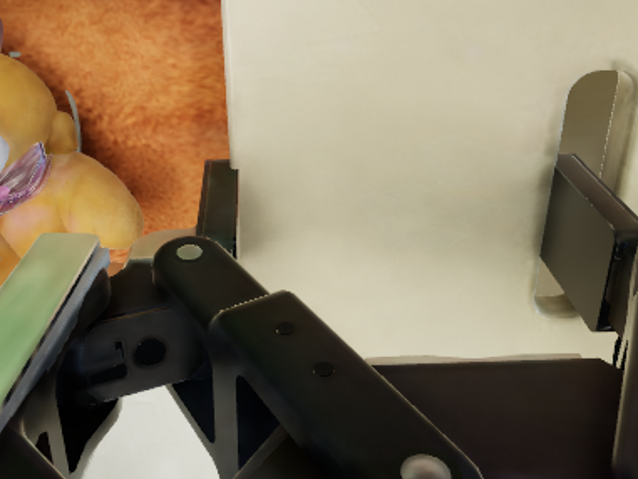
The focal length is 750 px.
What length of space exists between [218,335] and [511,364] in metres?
0.04

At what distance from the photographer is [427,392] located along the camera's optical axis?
3.78 inches

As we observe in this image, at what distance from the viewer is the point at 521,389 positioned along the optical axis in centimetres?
9.7

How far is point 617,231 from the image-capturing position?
0.438 feet

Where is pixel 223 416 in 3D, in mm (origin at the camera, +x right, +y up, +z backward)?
(-14, -25, -106)

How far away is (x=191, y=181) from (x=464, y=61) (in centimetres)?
9.0

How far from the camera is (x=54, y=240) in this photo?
0.370 feet

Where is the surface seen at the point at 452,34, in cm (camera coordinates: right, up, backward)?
(2.5, 3.9, -14.0)

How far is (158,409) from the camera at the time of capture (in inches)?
51.09

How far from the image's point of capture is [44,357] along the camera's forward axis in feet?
0.31

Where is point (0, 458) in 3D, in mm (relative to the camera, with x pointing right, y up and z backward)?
(-34, -24, -80)

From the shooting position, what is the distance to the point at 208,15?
178 millimetres

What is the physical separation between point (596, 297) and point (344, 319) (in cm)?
5.6

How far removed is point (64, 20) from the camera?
184 mm

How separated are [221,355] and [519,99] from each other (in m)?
0.08

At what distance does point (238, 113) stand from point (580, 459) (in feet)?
0.29

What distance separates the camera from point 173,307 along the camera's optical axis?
0.370 feet

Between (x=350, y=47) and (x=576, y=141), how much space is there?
0.503ft
